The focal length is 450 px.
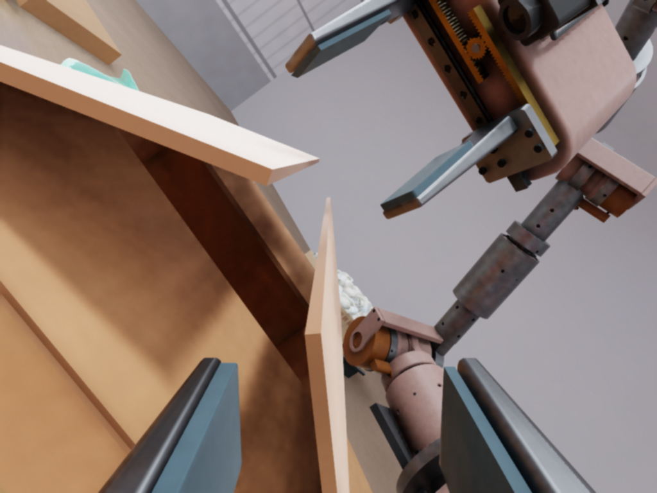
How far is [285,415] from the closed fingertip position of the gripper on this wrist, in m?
0.085

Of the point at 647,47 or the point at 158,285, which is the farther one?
the point at 647,47

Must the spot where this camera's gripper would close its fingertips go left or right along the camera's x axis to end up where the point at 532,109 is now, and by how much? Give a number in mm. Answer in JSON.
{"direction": "right", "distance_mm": 89}

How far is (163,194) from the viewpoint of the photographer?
179mm

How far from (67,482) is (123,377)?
0.022 metres

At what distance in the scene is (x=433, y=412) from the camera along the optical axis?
56.3cm

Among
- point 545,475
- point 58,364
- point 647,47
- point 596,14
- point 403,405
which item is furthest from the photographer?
point 403,405

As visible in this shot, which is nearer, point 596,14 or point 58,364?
point 58,364

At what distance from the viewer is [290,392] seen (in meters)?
0.180

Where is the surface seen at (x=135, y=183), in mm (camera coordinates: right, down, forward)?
(-69, -22, 162)

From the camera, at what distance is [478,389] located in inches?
2.89

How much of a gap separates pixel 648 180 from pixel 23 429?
2.108 feet

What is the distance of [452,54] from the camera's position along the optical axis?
22.2 centimetres

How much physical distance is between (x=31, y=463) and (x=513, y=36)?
209 mm

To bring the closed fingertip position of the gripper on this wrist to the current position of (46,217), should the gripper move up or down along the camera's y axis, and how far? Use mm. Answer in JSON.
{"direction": "up", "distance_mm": 39}

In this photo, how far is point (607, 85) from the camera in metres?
0.229

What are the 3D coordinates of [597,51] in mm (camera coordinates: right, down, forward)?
(136, -99, 230)

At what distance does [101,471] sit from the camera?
93 mm

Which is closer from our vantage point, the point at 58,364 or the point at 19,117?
the point at 58,364

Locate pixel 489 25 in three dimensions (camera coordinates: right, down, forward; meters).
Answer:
(0.071, -0.097, 0.200)

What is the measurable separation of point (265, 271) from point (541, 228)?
1.370ft

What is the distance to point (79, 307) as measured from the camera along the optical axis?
0.334ft

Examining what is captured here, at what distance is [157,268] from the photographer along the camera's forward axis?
0.142 m

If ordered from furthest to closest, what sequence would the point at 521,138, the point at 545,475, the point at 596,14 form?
1. the point at 596,14
2. the point at 521,138
3. the point at 545,475

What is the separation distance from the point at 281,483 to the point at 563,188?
59.2cm

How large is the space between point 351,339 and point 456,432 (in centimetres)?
61.0

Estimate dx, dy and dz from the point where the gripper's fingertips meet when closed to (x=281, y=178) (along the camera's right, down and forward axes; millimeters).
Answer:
(-13, -48, 19)
